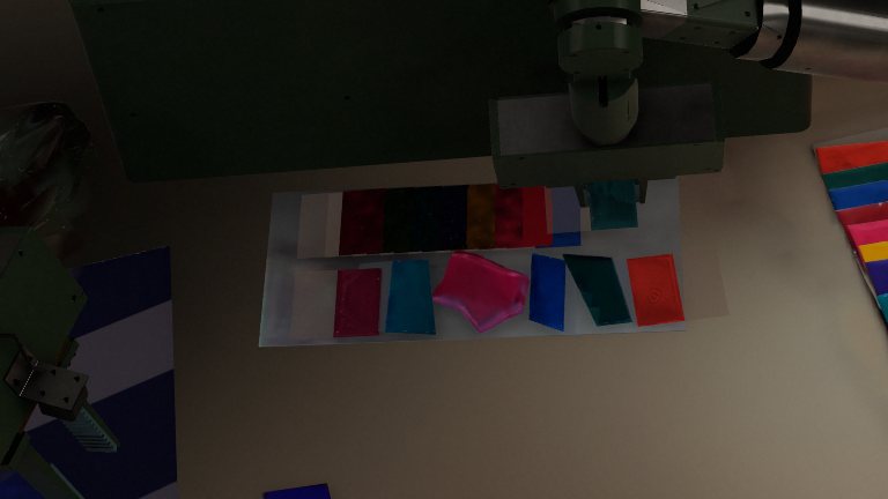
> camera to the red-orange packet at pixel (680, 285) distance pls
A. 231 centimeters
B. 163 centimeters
B
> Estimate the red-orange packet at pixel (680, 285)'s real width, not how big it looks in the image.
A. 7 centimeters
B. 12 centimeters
A
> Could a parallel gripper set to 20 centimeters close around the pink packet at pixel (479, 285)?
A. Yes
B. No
A
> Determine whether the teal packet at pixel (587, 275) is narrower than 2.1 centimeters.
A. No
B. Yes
A
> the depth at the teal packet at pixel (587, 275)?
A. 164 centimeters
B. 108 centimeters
A
